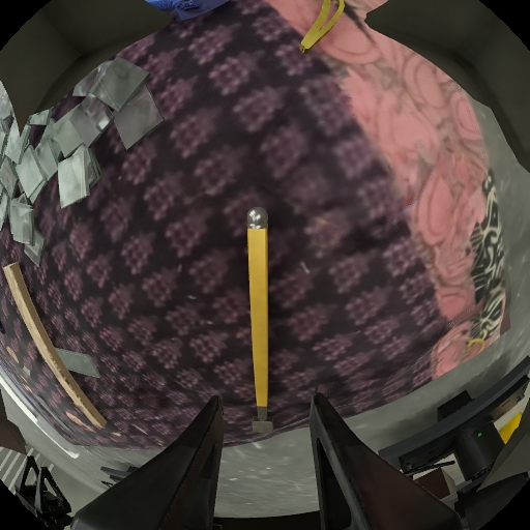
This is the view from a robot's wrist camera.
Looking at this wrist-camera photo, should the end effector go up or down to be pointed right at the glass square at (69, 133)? Up
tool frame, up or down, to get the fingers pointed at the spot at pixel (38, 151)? Up
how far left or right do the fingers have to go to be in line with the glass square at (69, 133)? Left by 12cm
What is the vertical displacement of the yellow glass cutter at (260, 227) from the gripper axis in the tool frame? Up by 7cm
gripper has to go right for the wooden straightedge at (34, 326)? No
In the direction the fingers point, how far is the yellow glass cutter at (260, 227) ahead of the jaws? Approx. 4cm
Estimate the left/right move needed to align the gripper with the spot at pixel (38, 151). Left by 16cm
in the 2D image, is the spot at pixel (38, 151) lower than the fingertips No
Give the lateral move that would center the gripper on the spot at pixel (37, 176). Left by 16cm
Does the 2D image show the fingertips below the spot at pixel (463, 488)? No
